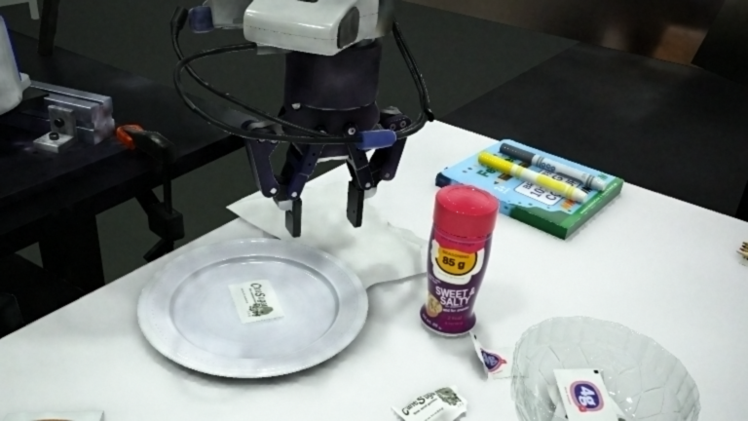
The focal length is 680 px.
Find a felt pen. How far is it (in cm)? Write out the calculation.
Pixel: (574, 173)
Edges: (531, 159), (605, 186)
Apparent span = √((605 - 531)² + (186 - 159)²) = 79 px
Real span ≈ 9.4 cm
Distance = focal length · real span / apparent span = 680 · 9.4 / 79 = 80.9 cm
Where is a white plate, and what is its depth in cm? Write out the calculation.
Pixel: (216, 340)
Edges: (137, 307), (367, 307)
Apparent span = 367 - 137 = 230 px
Real span ≈ 18.7 cm
Distance = focal length · real span / apparent span = 680 · 18.7 / 230 = 55.3 cm
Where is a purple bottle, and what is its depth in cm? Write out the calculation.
Pixel: (455, 315)
Edges: (426, 276), (481, 286)
Apparent span = √((481 - 426)² + (286 - 276)²) = 56 px
Real span ≈ 4.4 cm
Distance = focal length · real span / apparent span = 680 · 4.4 / 56 = 53.4 cm
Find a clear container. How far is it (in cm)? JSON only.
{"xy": [665, 378], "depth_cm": 48.4}
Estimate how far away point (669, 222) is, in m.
0.775
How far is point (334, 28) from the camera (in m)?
0.427
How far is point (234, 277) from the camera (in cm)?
61.3
